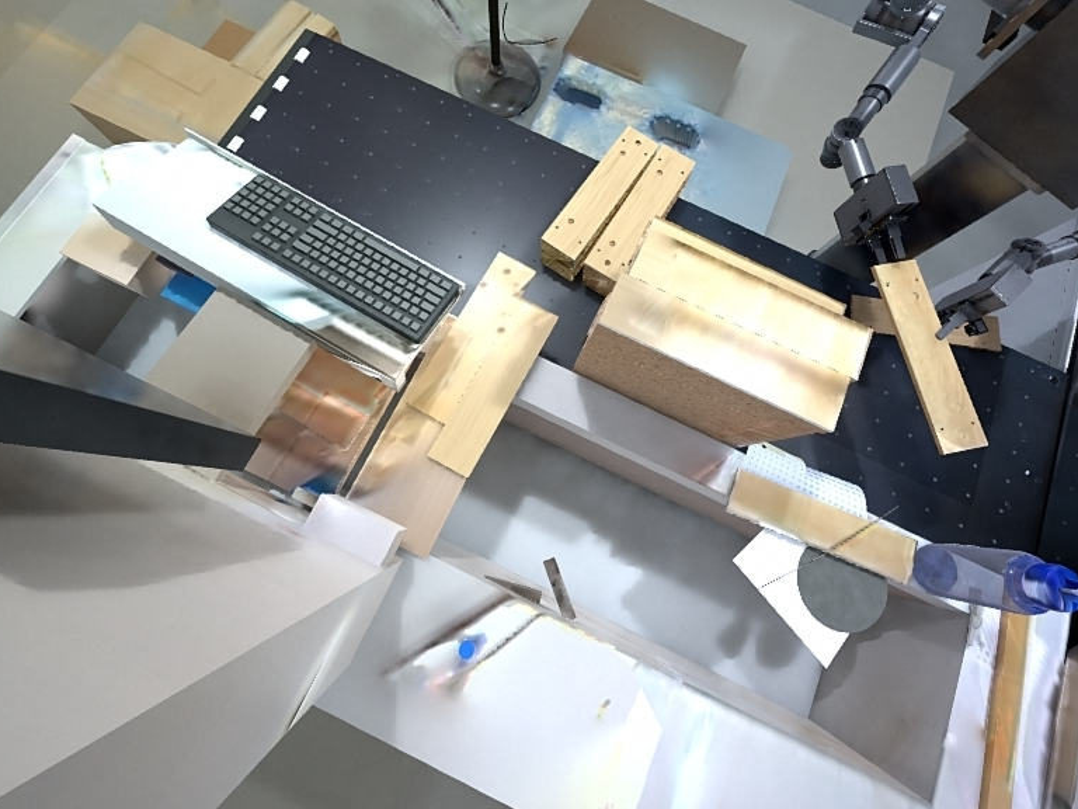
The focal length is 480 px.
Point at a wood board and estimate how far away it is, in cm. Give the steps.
Pixel: (938, 381)
Edges: (894, 262), (964, 449)
Span in pixels = √((964 - 894)² + (449 - 262)²) = 200 px
Actual span ≈ 38.0 cm
Depth = focal length × actual span / span in pixels = 480 × 38.0 / 200 = 91.2 cm
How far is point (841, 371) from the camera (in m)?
0.73
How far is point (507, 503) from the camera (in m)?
1.29
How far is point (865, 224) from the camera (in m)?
0.97
